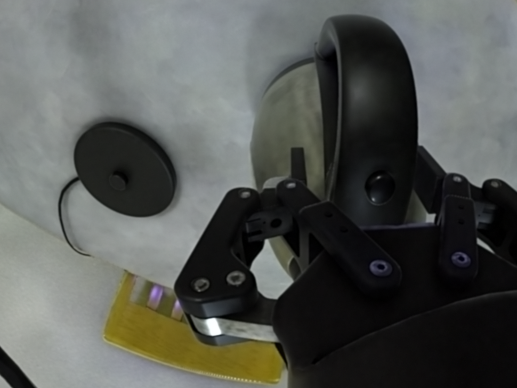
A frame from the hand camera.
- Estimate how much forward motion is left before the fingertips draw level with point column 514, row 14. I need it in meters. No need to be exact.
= 0.15
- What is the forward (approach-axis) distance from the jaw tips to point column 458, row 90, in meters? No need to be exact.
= 0.17
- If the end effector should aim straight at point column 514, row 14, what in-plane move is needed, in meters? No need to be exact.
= 0.22 to the right; 0.11 up
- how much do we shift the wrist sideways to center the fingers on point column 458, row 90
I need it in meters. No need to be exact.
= 0.16 to the right
